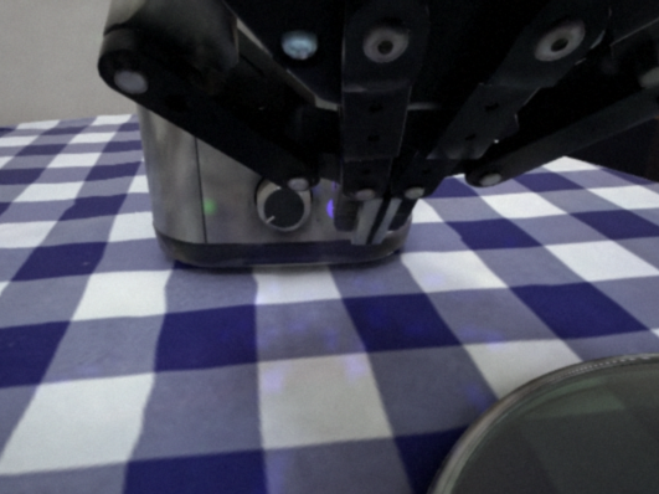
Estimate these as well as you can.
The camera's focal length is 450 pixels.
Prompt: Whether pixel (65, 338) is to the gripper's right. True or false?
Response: False

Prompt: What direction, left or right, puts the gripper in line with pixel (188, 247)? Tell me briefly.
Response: Left, no doubt.

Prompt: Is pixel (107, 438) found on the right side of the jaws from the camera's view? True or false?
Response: False

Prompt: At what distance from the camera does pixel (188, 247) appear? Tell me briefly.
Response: Looks like 9.3 in.

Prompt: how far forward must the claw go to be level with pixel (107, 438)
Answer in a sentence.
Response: Pixel (107, 438) is 0.5 in ahead.

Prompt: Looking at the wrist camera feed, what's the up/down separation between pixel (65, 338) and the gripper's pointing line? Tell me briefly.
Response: Should be 1.4 in down.

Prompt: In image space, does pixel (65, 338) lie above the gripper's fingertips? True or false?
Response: False.

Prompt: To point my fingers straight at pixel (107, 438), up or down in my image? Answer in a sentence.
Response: Head down to aim at pixel (107, 438).

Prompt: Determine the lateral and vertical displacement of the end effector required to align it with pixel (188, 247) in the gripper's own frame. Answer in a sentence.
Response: The gripper should go 3.2 in left and 0.6 in up.

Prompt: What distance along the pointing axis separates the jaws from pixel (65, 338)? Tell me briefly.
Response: 1.9 in forward.

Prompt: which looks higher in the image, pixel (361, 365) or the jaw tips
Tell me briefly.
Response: The jaw tips are higher in the image.

